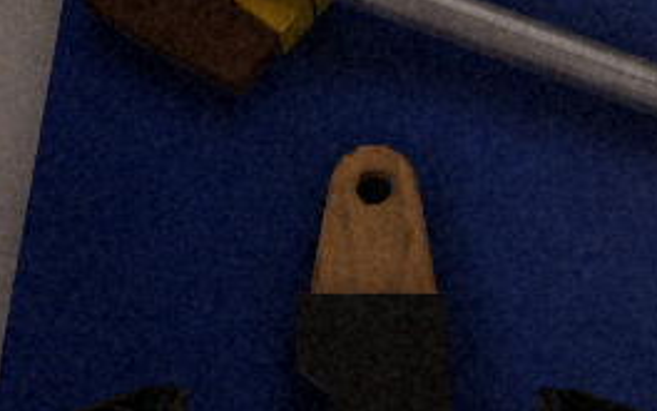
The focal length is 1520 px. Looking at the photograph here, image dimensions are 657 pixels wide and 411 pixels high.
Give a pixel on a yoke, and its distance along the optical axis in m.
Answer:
[379, 359], 0.224 m

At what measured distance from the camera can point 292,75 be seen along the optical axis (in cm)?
24.7

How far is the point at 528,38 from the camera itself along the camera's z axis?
232 mm

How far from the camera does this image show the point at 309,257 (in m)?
0.239

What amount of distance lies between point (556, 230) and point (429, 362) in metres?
0.032

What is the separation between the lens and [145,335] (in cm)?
23.7

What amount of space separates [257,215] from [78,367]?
0.036 metres

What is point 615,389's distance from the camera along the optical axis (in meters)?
0.232

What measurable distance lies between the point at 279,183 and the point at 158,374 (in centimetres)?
3.5

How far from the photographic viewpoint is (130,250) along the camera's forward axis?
0.240 meters

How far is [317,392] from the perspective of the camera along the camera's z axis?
23.4 cm

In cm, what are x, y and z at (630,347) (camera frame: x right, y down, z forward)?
(4.7, 2.2, 23.3)

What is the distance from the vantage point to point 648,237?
0.779 feet

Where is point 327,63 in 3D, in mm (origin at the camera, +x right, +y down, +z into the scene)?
(0, -23, 247)

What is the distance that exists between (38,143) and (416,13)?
0.064 meters
